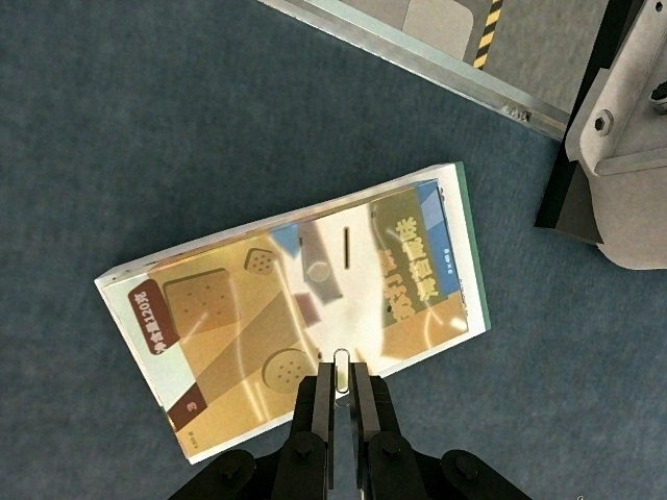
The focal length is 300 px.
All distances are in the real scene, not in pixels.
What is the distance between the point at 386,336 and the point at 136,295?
116mm

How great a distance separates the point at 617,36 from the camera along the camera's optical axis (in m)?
0.189

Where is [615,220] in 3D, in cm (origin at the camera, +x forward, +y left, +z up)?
(19.9, -18.8, 2.0)

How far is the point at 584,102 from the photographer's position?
19.5 centimetres

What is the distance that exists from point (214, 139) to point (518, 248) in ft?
0.708

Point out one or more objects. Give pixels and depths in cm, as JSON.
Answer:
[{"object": "yellow box", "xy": [225, 320], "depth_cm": 13.3}]

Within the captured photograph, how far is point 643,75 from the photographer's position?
0.628 ft

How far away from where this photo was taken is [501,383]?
23.8 centimetres

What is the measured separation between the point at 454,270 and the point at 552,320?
146 mm

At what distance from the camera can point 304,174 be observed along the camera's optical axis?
17.2 centimetres

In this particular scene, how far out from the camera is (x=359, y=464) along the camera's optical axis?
9.1cm

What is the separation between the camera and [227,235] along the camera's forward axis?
15.0 cm

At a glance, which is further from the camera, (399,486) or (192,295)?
(192,295)

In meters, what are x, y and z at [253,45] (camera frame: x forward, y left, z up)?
(0.155, 0.041, 0.106)

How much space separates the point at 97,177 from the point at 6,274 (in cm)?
6.4

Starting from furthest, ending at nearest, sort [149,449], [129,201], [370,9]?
[370,9] > [149,449] > [129,201]

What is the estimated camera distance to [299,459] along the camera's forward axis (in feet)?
0.256
